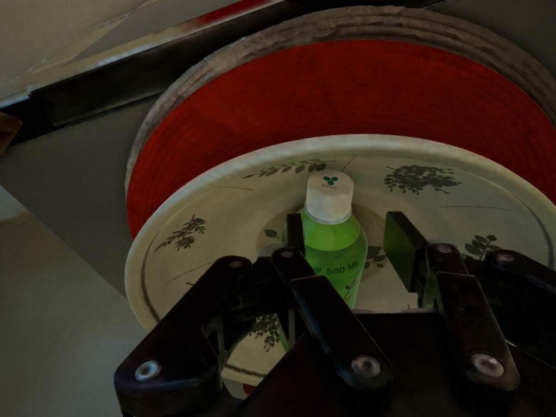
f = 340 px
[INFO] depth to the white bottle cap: 212 millimetres
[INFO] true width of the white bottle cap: 29 millimetres
